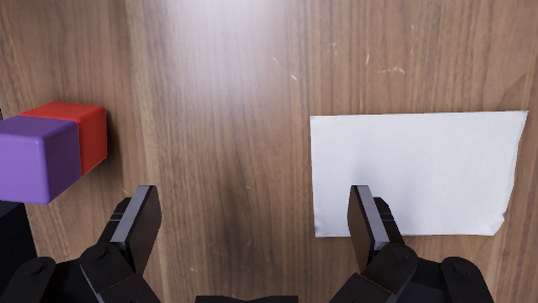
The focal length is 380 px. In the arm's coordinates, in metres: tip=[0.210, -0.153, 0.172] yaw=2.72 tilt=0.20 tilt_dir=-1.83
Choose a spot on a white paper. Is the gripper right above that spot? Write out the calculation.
White paper: at (448, 148)
Going straight down, the gripper lands at: (265, 125)
Offset right in the image ≈ 0.138 m
Offset up in the image ≈ -0.017 m
Image right, in the arm's axes = (cos(yaw), sin(yaw)) = (cos(2.72), sin(2.72)) = (-0.912, 0.409)
Image up, in the arm's axes = (-sin(yaw), cos(yaw)) = (-0.409, -0.912)
Move = offset right × image right + offset up × image up = 0.138 × (-0.912, 0.409) + (-0.017) × (-0.409, -0.912) = (-0.119, 0.072) m
Target = tip + move = (0.210, -0.153) + (-0.119, 0.072) = (0.091, -0.081) m
Distance to move = √((-0.119)² + 0.072²) = 0.139 m
Lined up (within 0.02 m)? 0.139 ≥ 0.02, so no
